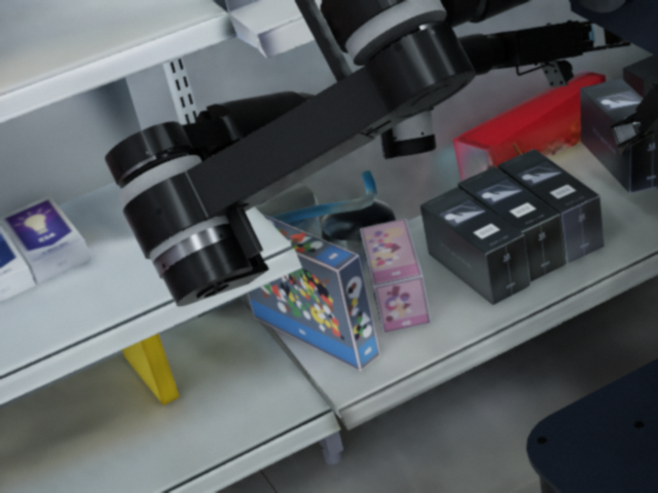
distance from camera to the yellow wedge near 151,363? No need to be exact. Use a full sentence. The estimated depth of the yellow wedge near 151,363 from the camera is 2.1 m.
From where this photo was taken, how far away is the black box near 540,255? No need to be exact. Use a full sentence. Along the camera's viewing axis, the black box near 540,255 is 2.2 m out.
How far away does point 510,415 sit from the point where this was shot? No need to be exact. Use a full sentence. The z-distance from the camera to point 510,415 is 2.2 m.
Please report the distance between the lens and point 491,280. No need to be exact. Use a full sentence. The estimated depth of point 491,280 from the camera is 2.2 m.
Compared with the pink box near 407,296, is point 514,43 farther from the camera? Nope
Ranking point 460,17 and point 612,156 by distance from the camera, which comes out farther? Use a full sentence. Given point 460,17 and point 612,156, the farther one from the lens is point 612,156.
Range to point 205,147? No need to be exact. Use a full sentence. Looking through the camera, point 205,147 is about 1.3 m away.
